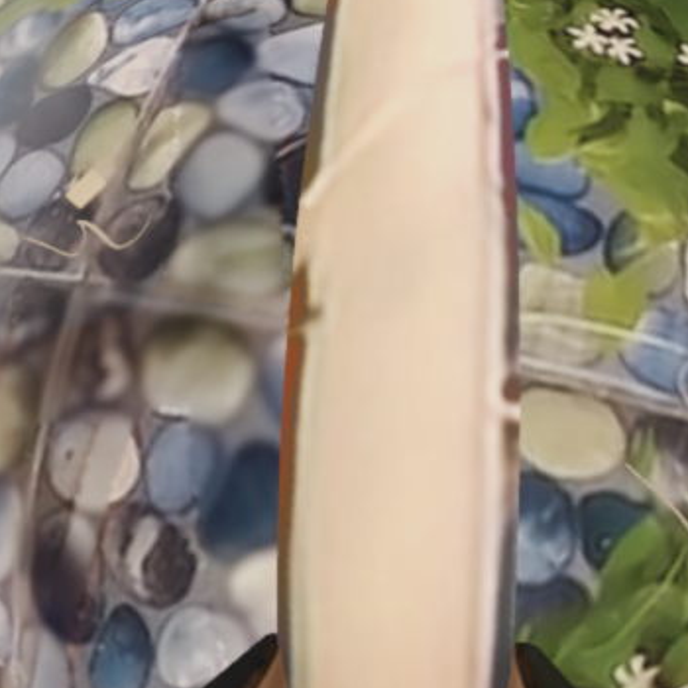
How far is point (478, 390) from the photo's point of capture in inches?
3.49

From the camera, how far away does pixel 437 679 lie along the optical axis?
0.077m

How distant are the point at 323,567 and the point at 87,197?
22.6cm

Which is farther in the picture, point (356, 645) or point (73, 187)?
point (73, 187)

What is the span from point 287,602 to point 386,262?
0.057 meters

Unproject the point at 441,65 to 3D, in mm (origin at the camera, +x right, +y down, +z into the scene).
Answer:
(17, -56, 106)

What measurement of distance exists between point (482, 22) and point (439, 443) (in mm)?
88

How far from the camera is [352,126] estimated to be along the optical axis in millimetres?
104

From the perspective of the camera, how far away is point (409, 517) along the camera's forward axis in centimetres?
8.4

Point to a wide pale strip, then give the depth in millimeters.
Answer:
(417, 384), 90 millimeters

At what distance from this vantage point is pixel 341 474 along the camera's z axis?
0.288 feet

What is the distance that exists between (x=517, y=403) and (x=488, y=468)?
0.037ft

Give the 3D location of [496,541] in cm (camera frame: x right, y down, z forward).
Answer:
(2.3, 3.0, 8.2)

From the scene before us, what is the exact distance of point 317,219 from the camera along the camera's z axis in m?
0.100

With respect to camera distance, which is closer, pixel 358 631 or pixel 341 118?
pixel 358 631

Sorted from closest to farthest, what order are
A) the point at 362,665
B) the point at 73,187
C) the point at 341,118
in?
1. the point at 362,665
2. the point at 341,118
3. the point at 73,187

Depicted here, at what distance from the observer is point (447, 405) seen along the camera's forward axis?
0.088m

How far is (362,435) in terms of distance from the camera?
89 millimetres
